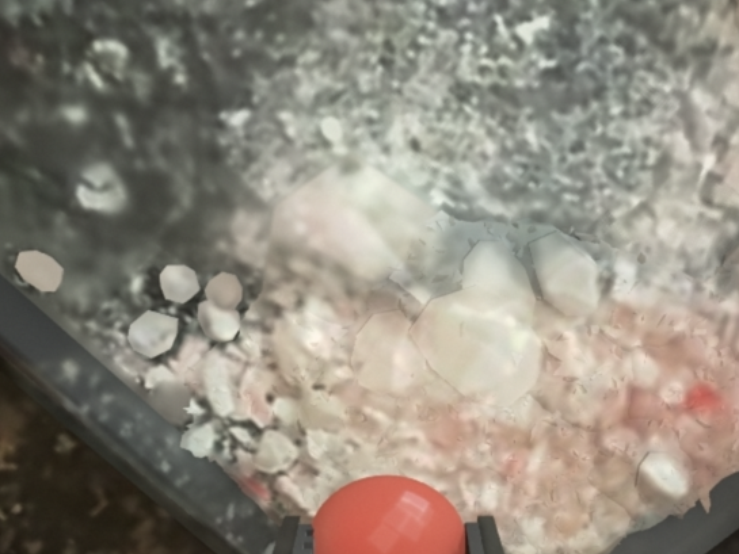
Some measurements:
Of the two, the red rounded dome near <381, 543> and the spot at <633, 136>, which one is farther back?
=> The spot at <633, 136>
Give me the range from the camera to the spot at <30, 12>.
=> 200 mm
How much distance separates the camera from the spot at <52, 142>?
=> 211 mm
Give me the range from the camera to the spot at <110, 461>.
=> 227 mm
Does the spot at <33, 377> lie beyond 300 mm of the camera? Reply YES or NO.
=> NO
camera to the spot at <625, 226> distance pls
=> 210 mm
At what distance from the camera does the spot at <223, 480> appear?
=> 239 mm
